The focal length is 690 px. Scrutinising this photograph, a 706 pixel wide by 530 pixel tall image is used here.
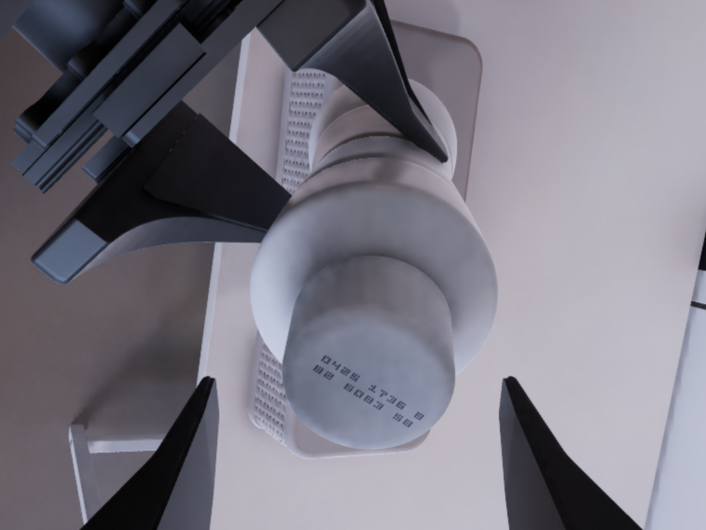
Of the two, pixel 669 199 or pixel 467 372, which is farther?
pixel 669 199

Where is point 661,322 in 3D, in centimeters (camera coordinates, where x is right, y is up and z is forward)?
(25.0, -4.6, 56.2)

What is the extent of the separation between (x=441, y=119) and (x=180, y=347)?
38.05 inches

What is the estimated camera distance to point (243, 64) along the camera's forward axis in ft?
1.26

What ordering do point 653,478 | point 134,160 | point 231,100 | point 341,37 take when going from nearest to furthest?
1. point 341,37
2. point 134,160
3. point 653,478
4. point 231,100

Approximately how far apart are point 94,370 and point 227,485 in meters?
0.78

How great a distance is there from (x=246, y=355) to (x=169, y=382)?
0.81 m

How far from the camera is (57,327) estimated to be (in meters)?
1.08

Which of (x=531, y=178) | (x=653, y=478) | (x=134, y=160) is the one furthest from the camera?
(x=653, y=478)

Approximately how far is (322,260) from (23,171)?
74 millimetres

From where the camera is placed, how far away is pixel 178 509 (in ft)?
0.45

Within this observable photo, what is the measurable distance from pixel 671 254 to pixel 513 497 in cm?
45.7

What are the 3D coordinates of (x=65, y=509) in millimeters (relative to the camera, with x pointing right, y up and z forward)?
(-469, -399, 1133)

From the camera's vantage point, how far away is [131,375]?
1143 millimetres

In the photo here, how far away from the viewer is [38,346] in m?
1.07

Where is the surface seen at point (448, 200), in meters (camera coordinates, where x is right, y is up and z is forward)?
(0.024, 0.017, 0.178)

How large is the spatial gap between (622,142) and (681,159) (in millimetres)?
65

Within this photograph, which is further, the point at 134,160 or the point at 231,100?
the point at 231,100

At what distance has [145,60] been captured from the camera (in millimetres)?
145

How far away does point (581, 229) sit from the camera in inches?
20.02

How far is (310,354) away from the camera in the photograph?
15.0 centimetres

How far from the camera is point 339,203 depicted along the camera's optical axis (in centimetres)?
17.2

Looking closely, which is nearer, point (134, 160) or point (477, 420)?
point (134, 160)
